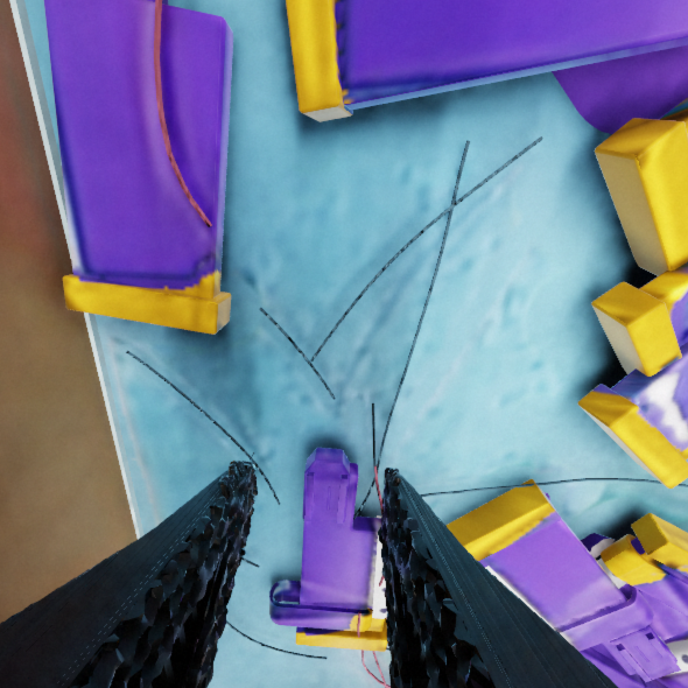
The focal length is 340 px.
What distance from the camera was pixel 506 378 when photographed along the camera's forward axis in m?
0.097

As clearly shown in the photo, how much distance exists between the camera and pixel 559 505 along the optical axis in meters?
0.116

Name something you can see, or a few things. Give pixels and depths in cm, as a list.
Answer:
- purple plastic module [666, 420]: 8.7 cm

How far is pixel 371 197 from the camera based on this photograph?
7.8 centimetres

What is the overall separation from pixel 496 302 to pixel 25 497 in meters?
0.120

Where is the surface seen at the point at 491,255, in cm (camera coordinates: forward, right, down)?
(8.3, 3.6, -2.1)

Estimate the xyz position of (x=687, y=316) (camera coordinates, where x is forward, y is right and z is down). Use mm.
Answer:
(76, 75, -6)

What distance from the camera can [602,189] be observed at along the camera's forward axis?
7.7 cm

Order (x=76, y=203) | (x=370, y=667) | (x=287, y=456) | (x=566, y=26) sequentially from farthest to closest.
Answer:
1. (x=370, y=667)
2. (x=287, y=456)
3. (x=76, y=203)
4. (x=566, y=26)

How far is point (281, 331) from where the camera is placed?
3.45 inches

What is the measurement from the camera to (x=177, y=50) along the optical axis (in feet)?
0.203

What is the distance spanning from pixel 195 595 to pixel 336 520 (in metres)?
0.058

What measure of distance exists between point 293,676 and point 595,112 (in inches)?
9.35

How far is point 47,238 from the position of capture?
0.075 m

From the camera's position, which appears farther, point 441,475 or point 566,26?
point 441,475

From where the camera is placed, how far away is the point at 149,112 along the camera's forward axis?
65mm

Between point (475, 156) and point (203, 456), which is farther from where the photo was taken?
point (203, 456)
